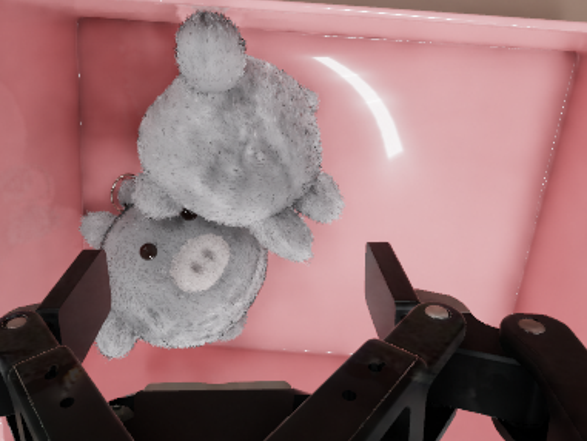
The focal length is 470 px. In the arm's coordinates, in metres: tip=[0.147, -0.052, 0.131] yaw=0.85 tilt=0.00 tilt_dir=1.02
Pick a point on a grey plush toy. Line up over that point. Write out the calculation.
Grey plush toy: at (254, 171)
Spot straight below the gripper: (245, 202)
Gap right in the picture ≈ 0.005 m
Gap up in the picture ≈ 0.017 m
Picture right, in the arm's axes = (cos(yaw), sin(yaw)) = (cos(0.85), sin(0.85)) = (0.660, 0.751)
Picture up, in the arm's axes = (-sin(yaw), cos(yaw)) = (-0.751, 0.660)
Move = gap right × picture right + gap up × picture up = 0.005 × (0.660, 0.751) + 0.017 × (-0.751, 0.660) = (-0.009, 0.015) m
Goal = tip + move = (0.147, -0.052) + (-0.009, 0.015) = (0.138, -0.037) m
Distance to move = √((-0.009)² + 0.015²) = 0.017 m
Lined up before moving (within 0.02 m)? 0.017 < 0.02, so yes
